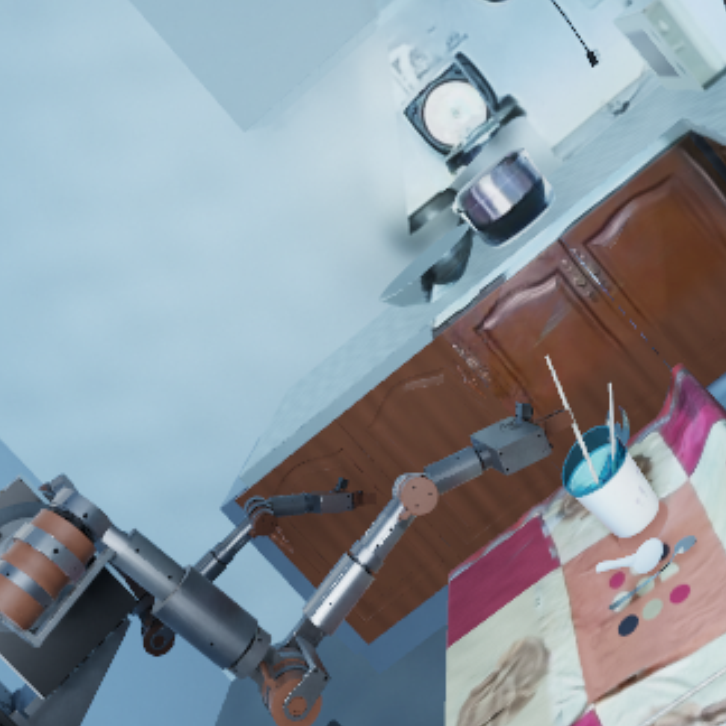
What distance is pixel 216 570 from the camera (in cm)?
208.1

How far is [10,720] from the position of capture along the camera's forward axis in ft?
4.773

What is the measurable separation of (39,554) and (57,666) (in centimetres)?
38.4

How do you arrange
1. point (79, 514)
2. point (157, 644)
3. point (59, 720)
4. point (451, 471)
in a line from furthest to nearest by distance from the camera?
point (157, 644), point (59, 720), point (451, 471), point (79, 514)

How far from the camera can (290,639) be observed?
1.307m

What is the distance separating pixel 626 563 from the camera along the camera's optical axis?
4.623 feet

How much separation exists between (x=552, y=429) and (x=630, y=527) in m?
0.214

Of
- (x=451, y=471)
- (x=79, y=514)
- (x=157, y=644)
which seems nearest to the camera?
(x=79, y=514)

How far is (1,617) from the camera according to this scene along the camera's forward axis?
110.2 centimetres

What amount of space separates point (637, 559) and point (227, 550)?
1029 mm

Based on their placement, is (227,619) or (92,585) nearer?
(227,619)

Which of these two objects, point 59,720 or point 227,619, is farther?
point 59,720

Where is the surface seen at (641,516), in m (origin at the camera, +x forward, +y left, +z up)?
(1.438, -0.467, -0.253)

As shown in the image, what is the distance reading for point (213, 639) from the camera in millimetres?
1198

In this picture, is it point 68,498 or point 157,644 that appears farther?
point 157,644

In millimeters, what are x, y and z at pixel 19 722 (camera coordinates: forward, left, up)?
(1466, 524, -543)

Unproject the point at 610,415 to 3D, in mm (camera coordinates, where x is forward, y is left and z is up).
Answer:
(1449, -424, -89)

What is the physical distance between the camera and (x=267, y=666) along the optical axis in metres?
1.227

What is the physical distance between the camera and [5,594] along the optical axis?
109.0 centimetres

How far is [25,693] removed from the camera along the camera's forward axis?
1543mm

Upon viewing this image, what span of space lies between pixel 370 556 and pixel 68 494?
17.11 inches

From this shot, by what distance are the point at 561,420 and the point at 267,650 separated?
568mm

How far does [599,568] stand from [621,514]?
0.096 m
